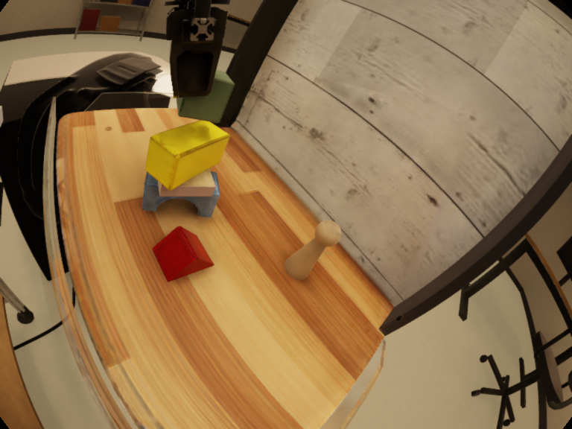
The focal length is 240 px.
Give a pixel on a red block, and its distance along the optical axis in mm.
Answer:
[173, 250], 150 mm

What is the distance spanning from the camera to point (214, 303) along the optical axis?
0.152 meters

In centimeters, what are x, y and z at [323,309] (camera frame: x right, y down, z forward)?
(3.2, 8.0, 19.1)

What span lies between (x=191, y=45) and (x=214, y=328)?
162mm

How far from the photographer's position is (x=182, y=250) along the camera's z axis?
0.490 feet

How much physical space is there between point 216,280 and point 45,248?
1.914ft

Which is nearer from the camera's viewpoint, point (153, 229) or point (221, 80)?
point (221, 80)

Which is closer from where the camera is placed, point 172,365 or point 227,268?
point 172,365

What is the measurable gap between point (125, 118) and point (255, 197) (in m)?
0.199

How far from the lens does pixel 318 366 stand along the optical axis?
0.492 feet

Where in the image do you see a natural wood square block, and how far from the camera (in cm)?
(196, 185), 16.4 cm

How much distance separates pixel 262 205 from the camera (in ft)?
0.815

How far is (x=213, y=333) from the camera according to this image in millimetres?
136

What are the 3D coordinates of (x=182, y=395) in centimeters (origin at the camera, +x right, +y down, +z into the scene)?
(-5.7, 10.1, 9.9)

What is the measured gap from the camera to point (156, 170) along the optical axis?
143 millimetres

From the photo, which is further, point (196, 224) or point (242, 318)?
point (196, 224)

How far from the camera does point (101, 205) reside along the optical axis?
15.3 cm

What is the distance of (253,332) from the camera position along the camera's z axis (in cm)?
14.9

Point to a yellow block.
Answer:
(194, 146)

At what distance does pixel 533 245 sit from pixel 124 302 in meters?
1.789
